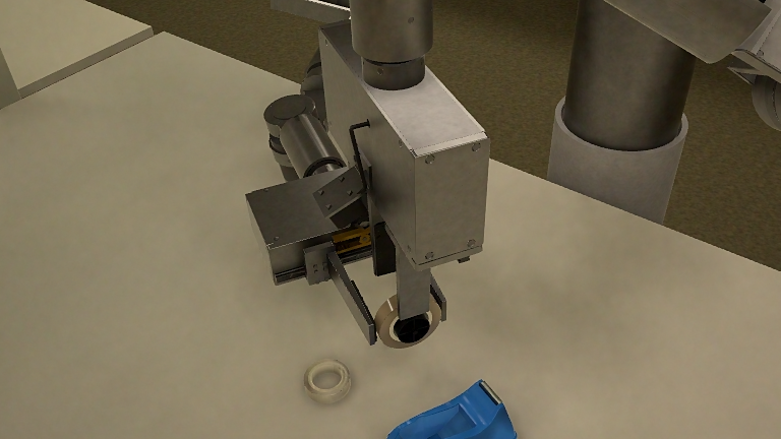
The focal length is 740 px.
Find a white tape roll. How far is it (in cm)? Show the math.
Position in the image: (334, 364)
Endpoints: (304, 381), (350, 381)
Apparent size = 350 - 304 = 46 px
Real size ≈ 4.1 cm
Depth = focal length * real size / apparent size = 740 * 4.1 / 46 = 66.0 cm
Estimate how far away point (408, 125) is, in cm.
40.1
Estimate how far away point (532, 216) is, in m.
0.837
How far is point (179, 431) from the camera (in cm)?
63.8
